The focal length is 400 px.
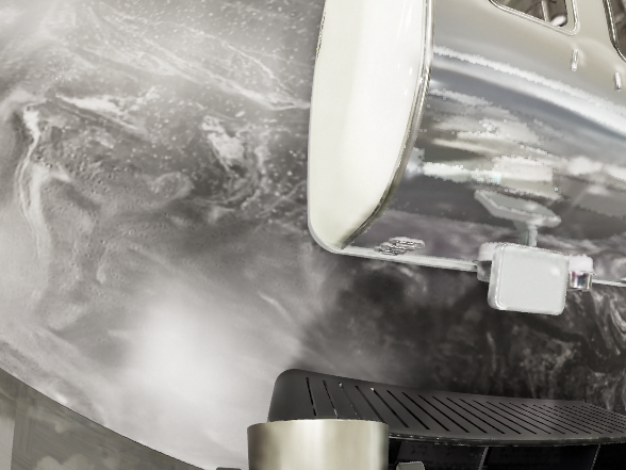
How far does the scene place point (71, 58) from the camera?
0.261m

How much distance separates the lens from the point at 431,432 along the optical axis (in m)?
0.150

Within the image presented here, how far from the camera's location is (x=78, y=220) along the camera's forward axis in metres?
0.249

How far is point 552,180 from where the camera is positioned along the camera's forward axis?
106 millimetres

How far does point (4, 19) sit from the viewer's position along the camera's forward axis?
262 mm

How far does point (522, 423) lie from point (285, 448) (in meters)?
0.153

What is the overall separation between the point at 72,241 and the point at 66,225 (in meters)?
0.013

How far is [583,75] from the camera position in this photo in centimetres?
9.2

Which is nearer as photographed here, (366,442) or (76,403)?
(366,442)

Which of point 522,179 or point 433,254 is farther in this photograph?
point 433,254

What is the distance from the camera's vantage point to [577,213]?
115 mm

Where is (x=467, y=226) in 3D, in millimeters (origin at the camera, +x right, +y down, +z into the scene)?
(55, -3, 134)

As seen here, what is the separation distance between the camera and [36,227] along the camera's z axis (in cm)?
24.7

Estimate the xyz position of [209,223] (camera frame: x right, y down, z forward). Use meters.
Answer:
(-0.068, -0.008, 0.254)

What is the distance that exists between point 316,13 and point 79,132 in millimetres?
200

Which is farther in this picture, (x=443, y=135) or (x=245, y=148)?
(x=245, y=148)

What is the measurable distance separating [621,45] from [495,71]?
9.4 cm

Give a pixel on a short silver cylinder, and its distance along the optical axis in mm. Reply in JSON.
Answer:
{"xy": [279, 469], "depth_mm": 87}
